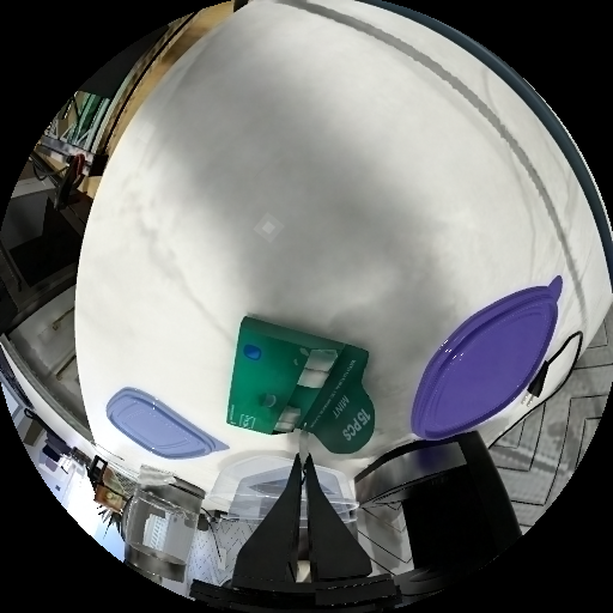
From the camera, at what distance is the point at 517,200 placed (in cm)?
7.3

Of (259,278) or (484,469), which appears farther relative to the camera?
(484,469)

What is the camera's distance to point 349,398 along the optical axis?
0.124 metres

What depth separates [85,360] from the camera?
12.9 centimetres

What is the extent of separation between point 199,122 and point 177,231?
5.2cm

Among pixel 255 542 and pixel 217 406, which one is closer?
pixel 255 542

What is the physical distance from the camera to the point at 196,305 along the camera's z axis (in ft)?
0.339

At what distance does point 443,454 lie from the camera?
0.160 meters

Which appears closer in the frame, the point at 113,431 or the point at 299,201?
the point at 299,201

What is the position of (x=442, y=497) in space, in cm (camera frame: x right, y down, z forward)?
(19.3, 27.2, 17.9)

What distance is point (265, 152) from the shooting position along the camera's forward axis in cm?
7.1

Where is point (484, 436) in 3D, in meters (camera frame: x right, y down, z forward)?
(0.286, 0.209, 0.221)

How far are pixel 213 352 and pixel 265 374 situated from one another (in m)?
0.036

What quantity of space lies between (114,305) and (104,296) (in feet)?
0.034

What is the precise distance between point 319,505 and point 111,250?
17.1cm

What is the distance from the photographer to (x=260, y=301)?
0.103m

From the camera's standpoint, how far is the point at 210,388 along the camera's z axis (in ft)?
0.439
